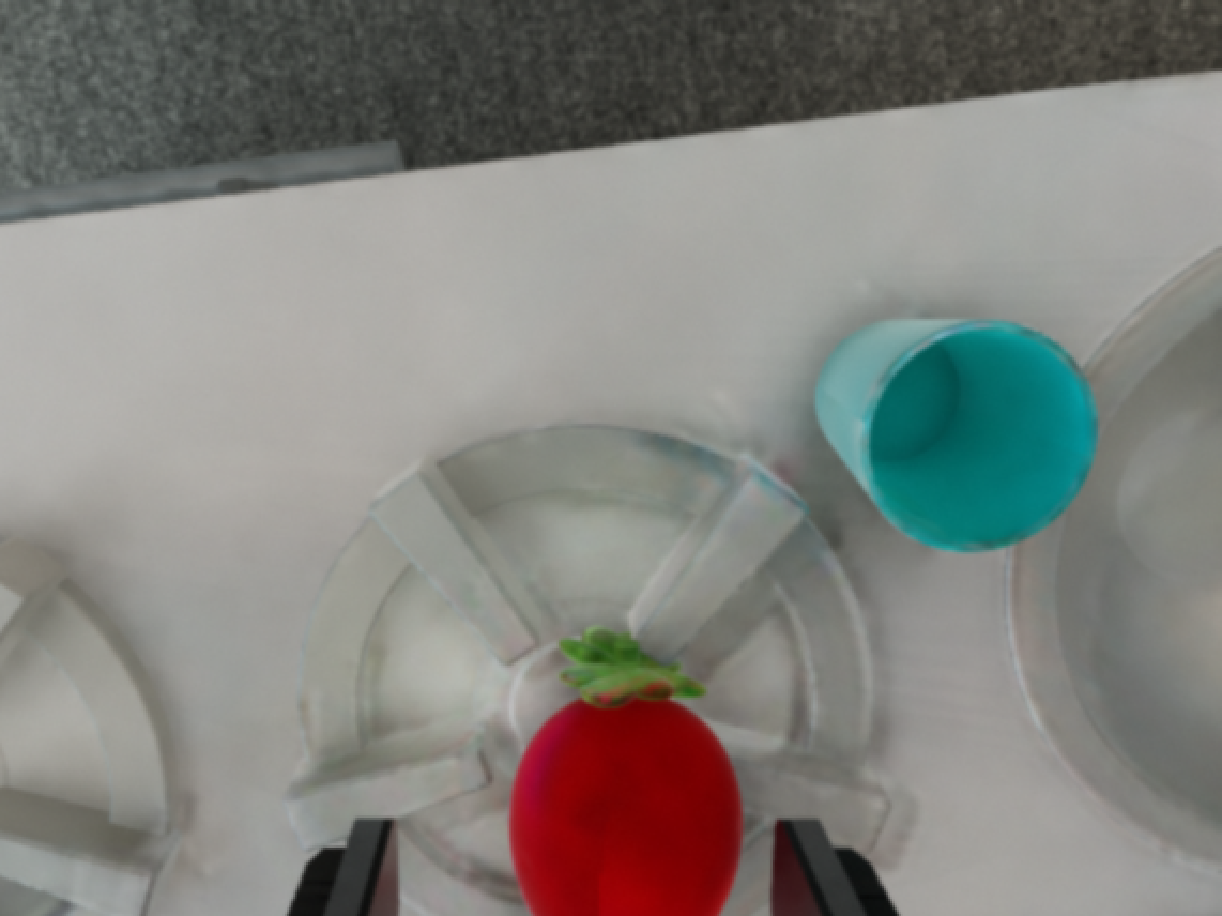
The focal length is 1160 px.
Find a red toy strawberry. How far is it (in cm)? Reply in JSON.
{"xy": [621, 863], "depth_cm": 21.2}
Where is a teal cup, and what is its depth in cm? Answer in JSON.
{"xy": [985, 454], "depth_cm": 23.2}
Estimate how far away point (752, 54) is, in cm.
70.4
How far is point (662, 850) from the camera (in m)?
0.213
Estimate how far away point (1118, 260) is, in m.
0.245
